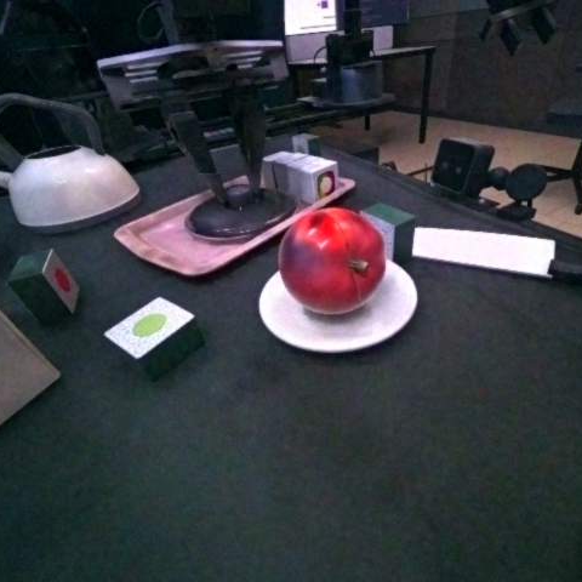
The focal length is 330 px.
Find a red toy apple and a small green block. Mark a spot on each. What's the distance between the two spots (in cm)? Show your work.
Red toy apple: pixel (312, 260), depth ~ 16.7 cm
Small green block: pixel (49, 302), depth ~ 22.3 cm
Gap across the image ~ 18.3 cm
Depth gap = 22.3 - 16.7 = 5.6 cm
Straight-line distance = sqrt(gap across the image**2 + depth gap**2) = sqrt(18.3**2 + 5.6**2) = 19.1 cm
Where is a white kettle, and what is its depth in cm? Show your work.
Position in the image: (97, 187)
Opposite edges: (8, 190), (99, 129)
Size in the image = sqrt((99 - 8)**2 + (190 - 129)**2) = 110 px
Physical size ~ 10.9 cm
Distance = focal length * physical size / size in the image = 330 * 10.9 / 110 = 32.7 cm
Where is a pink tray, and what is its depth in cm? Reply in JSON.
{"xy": [160, 229], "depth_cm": 33.1}
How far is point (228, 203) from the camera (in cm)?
33.1
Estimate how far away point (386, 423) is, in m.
0.148
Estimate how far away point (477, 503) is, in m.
0.121
